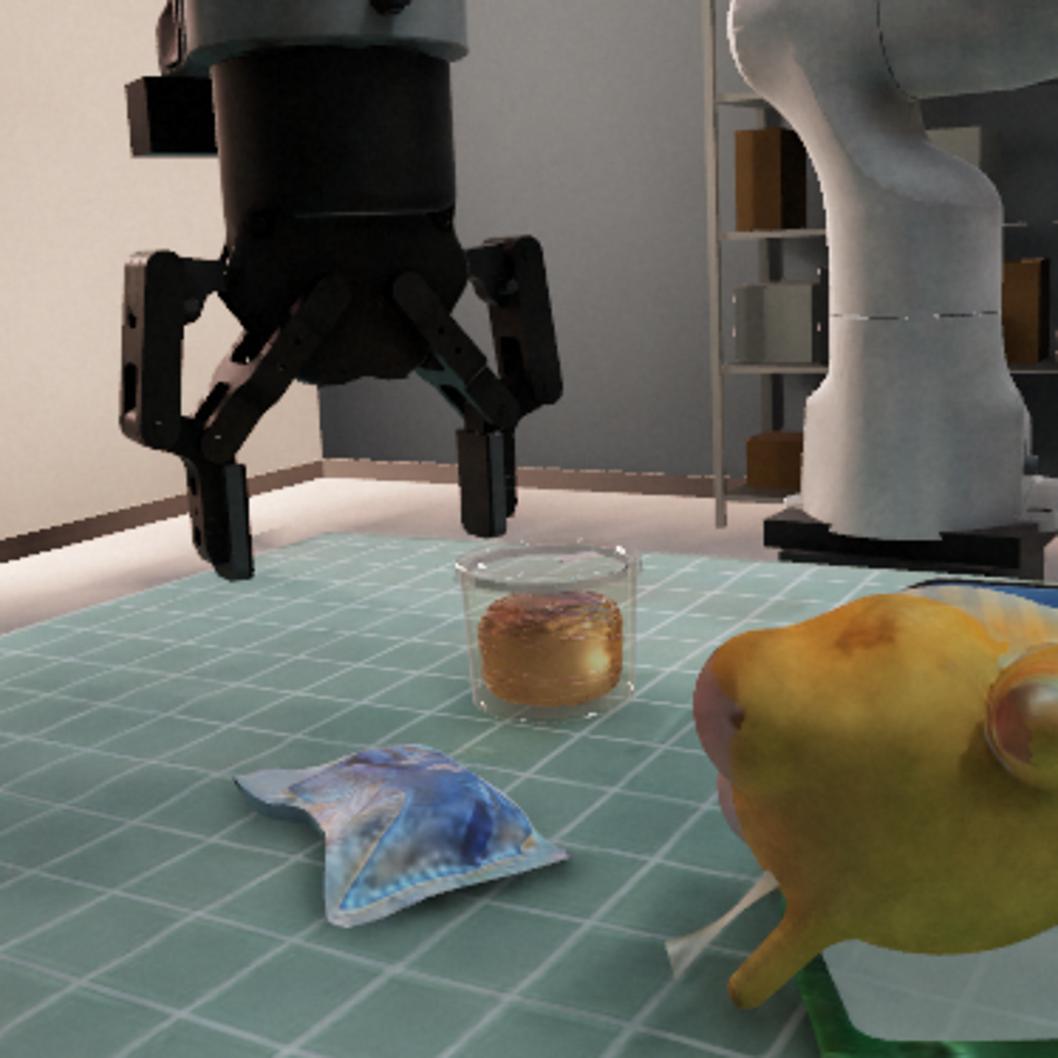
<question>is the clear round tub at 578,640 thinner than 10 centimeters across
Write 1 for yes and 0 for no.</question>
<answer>1</answer>
